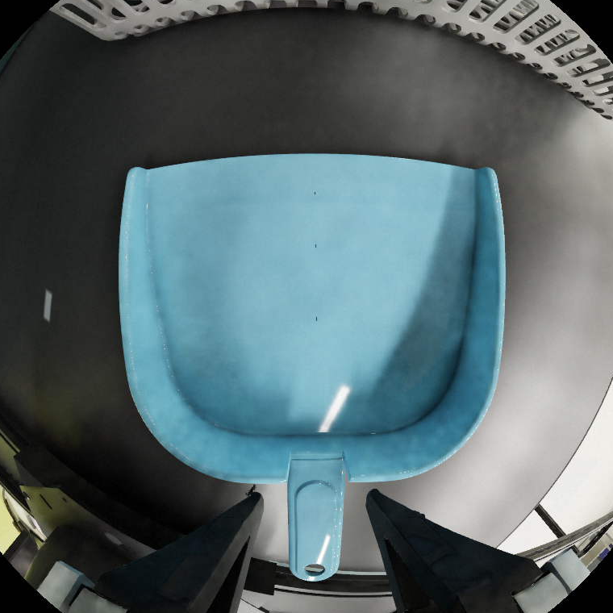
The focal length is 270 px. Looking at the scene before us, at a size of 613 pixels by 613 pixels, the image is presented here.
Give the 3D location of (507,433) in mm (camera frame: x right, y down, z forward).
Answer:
(124, 78, 120)

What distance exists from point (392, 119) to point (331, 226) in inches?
2.35

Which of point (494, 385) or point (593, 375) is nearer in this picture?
point (494, 385)

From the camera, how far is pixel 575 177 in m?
0.097

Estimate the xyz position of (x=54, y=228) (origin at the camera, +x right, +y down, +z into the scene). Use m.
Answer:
(-0.144, -0.044, 0.102)

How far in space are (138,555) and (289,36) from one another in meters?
0.292

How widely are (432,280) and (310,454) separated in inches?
3.50

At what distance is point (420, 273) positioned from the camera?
0.338 ft

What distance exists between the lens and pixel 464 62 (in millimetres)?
88

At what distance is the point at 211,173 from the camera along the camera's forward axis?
0.320ft

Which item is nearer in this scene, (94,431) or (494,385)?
(494,385)

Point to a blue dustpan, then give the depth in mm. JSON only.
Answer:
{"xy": [275, 288], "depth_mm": 105}

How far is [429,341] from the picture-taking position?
0.108 m

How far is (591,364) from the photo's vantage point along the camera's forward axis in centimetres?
11.5

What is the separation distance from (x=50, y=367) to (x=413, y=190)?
0.226 metres

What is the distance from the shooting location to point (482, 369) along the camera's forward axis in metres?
0.091

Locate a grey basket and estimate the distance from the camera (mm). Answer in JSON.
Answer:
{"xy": [381, 10], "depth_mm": 69}

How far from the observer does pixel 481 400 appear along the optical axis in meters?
0.087

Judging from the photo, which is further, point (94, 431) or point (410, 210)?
point (94, 431)
